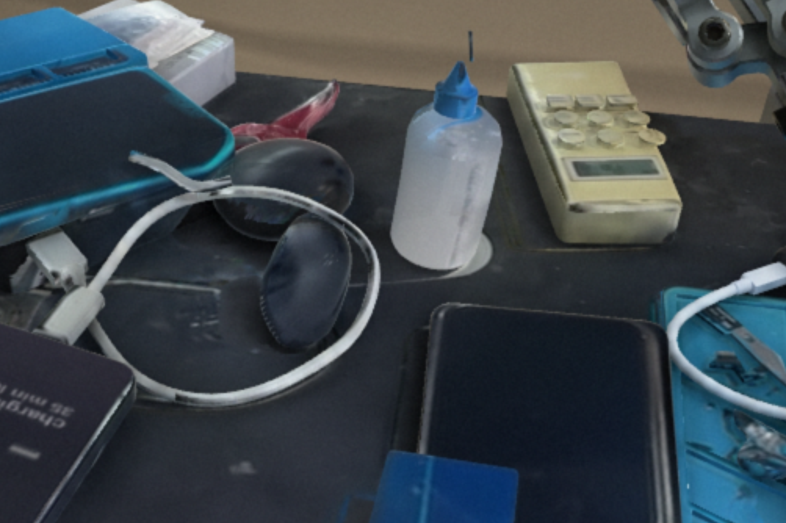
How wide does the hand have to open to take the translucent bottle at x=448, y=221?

about 0.035 metres

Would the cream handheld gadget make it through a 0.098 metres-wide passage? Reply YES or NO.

YES

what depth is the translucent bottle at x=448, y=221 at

about 0.449 metres

